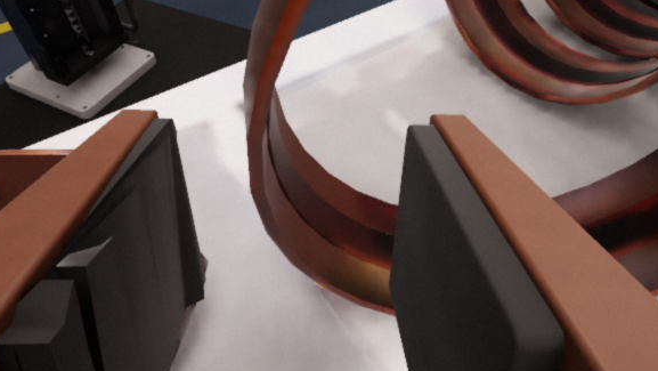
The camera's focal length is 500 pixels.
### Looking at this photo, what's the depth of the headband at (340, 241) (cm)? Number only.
15.2

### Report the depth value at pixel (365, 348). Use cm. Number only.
16.1

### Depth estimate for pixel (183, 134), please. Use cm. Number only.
22.6

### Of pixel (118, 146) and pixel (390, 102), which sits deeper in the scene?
pixel (390, 102)

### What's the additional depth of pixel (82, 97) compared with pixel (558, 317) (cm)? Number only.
74.8

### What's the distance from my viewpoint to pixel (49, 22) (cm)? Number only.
73.2

